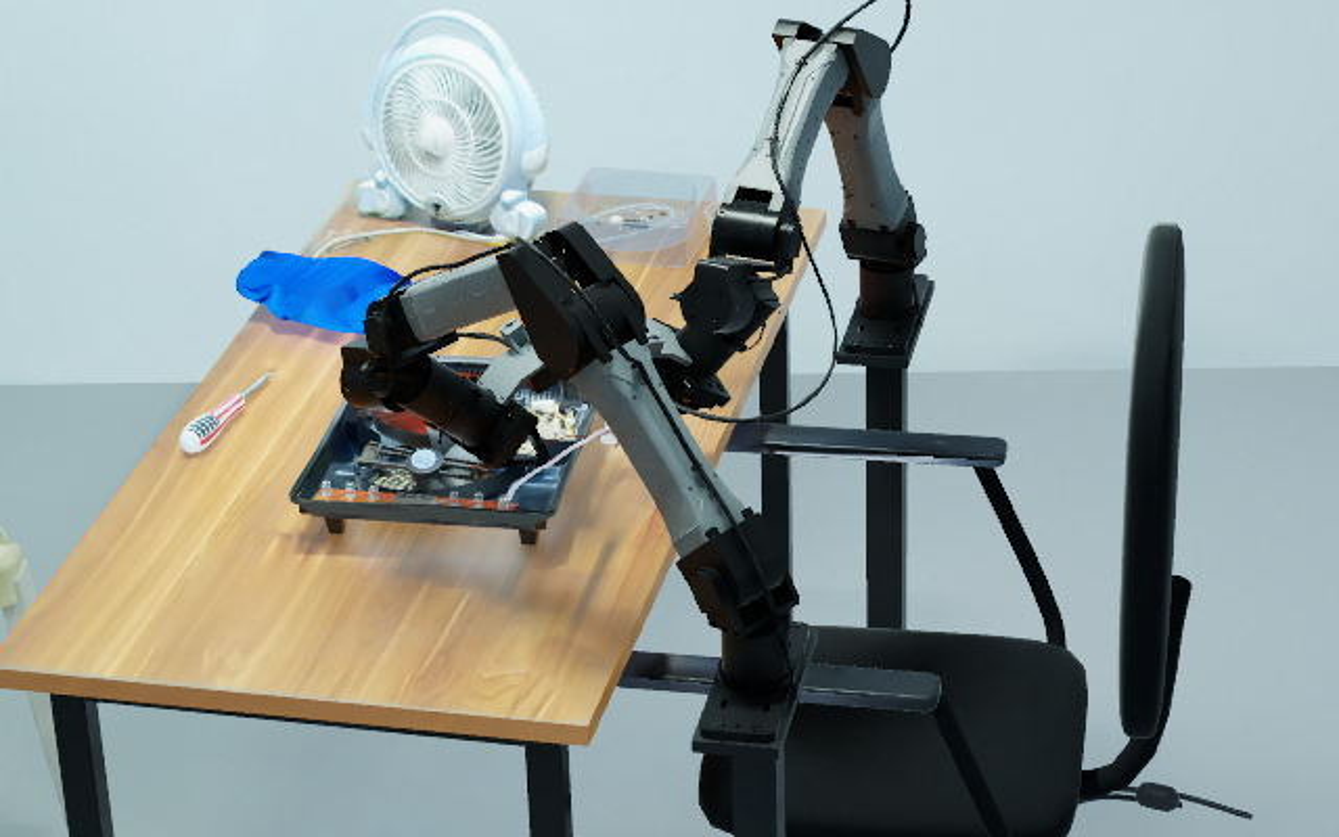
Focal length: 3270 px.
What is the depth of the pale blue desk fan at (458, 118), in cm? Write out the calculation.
Physical span ≈ 26.0 cm
Edges: (450, 225), (466, 12)
Apparent span = √((466 - 450)² + (225 - 12)²) = 214 px
Depth = focal length × physical span / apparent span = 3270 × 26.0 / 214 = 397.3 cm
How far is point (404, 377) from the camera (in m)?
3.177
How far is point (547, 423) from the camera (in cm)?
345.6
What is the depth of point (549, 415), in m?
3.471
